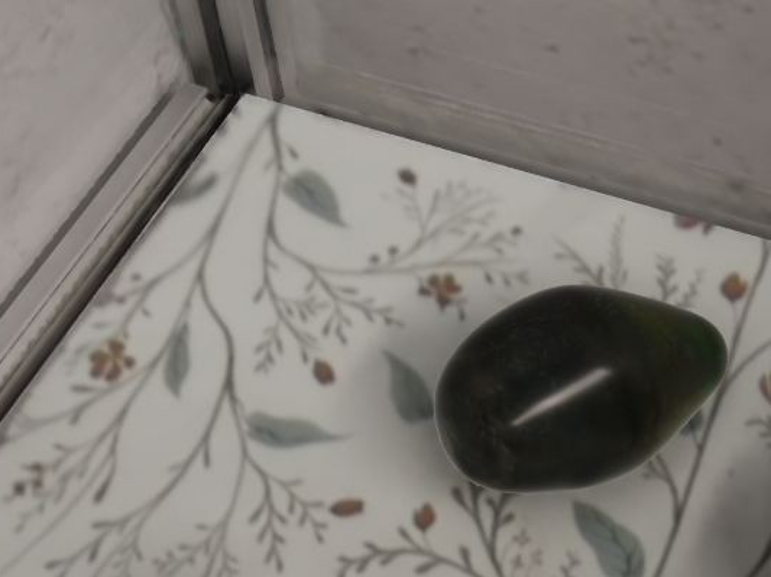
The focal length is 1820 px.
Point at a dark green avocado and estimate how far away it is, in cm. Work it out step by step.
Position in the image: (522, 369)
Edge pixels: (435, 421), (727, 348)
Size in the image = √((727 − 435)² + (421 − 348)²) = 301 px
Real size ≈ 8.9 cm
Distance from the camera = focal length × real size / size in the image = 1820 × 8.9 / 301 = 53.8 cm
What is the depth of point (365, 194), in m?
0.626
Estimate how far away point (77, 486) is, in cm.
56.2
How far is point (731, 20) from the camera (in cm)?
61.5
